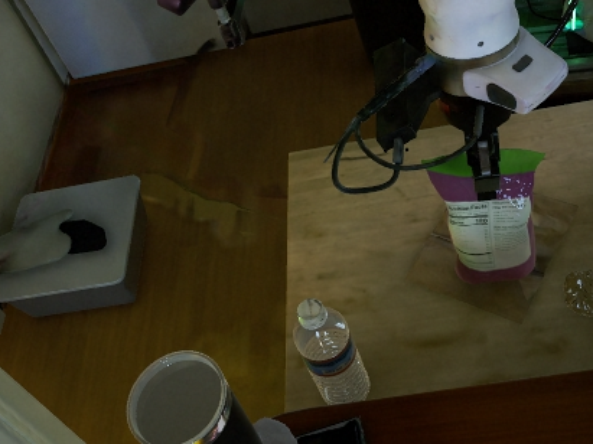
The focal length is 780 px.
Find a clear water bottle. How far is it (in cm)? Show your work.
Pixel: (322, 358)
Endpoints: (308, 369), (356, 348)
Span in the image = sqrt((356 - 308)^2 + (369 - 348)^2) = 52 px
True span: about 5.9 cm
Depth = focal length * true span / span in the image = 780 * 5.9 / 52 = 88.5 cm
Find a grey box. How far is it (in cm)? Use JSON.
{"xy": [90, 299], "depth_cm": 226.7}
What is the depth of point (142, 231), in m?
2.42
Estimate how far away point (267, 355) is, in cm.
208.9
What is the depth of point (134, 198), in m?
2.35
